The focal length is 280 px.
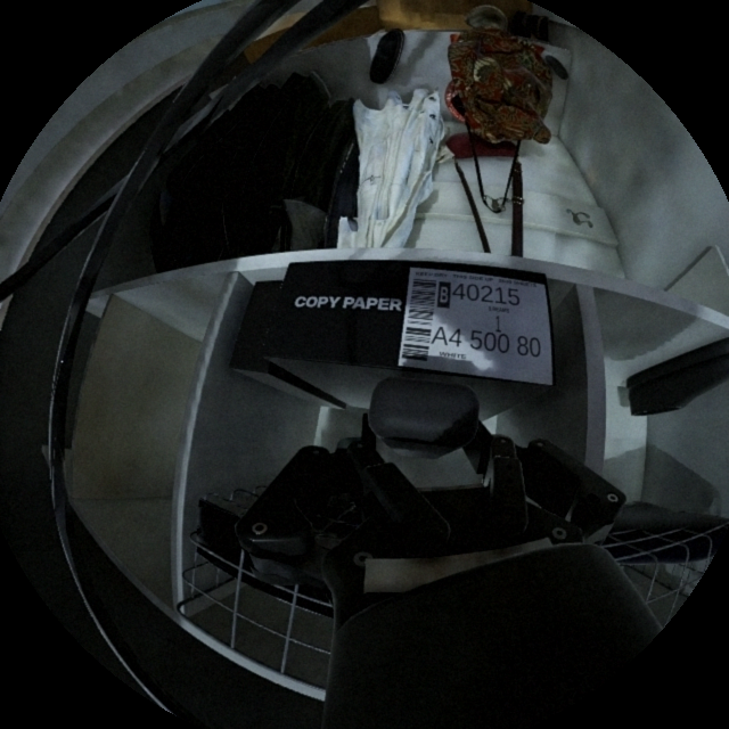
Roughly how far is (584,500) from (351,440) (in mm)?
107

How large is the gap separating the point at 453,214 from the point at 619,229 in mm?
459

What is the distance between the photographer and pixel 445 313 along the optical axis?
0.615ft

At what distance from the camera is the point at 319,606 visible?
0.480 feet

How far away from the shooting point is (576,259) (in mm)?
476

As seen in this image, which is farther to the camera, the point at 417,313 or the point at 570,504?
the point at 417,313

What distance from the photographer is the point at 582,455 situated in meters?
0.146

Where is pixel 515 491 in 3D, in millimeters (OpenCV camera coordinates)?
(49, 41, 74)

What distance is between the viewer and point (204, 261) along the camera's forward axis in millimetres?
602

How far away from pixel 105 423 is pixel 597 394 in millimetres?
701

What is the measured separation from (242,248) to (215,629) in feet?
2.240

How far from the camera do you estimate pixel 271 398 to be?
349 millimetres

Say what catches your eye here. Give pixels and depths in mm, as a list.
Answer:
- grey case (440,431): 111 mm
- copy paper box (439,305): 190 mm
- white jacket (404,157): 469 mm

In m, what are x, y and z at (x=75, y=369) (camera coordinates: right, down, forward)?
(-0.808, 0.014, 0.464)

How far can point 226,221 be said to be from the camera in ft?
1.715

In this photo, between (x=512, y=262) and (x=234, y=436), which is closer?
(x=512, y=262)

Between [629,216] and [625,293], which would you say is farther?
[629,216]

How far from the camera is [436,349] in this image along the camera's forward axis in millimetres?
182
